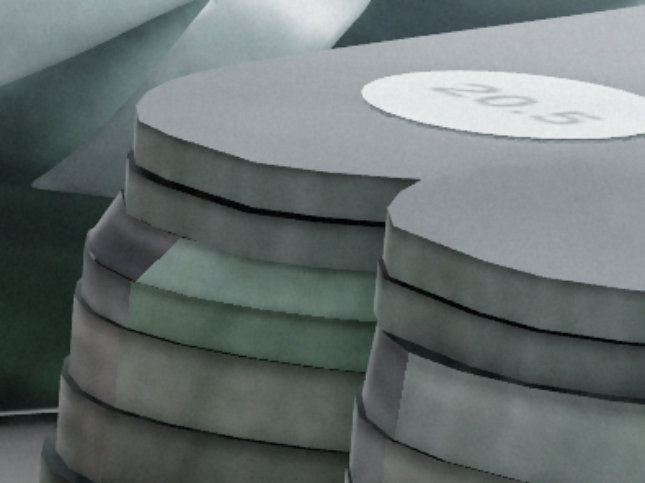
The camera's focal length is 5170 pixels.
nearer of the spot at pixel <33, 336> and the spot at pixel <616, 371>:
the spot at pixel <616, 371>
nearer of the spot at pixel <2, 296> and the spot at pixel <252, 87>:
the spot at pixel <252, 87>
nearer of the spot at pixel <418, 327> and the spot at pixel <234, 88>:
the spot at pixel <418, 327>
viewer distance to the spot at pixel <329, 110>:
19 inches
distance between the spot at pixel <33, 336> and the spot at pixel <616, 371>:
12 inches
